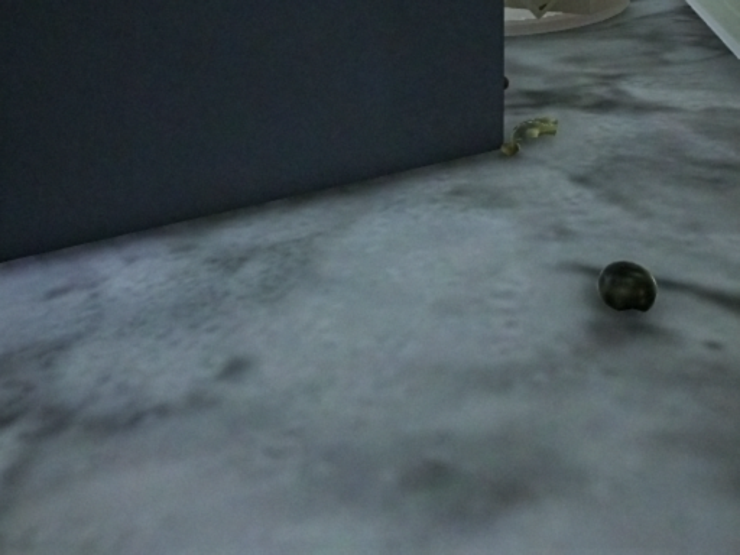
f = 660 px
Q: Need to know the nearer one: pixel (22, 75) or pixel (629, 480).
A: pixel (629, 480)
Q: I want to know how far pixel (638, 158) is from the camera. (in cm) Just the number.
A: 13.7
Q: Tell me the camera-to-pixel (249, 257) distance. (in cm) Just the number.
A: 11.9
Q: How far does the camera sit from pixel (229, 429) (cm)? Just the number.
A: 8.2
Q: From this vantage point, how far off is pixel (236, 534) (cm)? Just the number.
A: 6.9
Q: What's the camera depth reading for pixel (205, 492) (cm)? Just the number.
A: 7.4
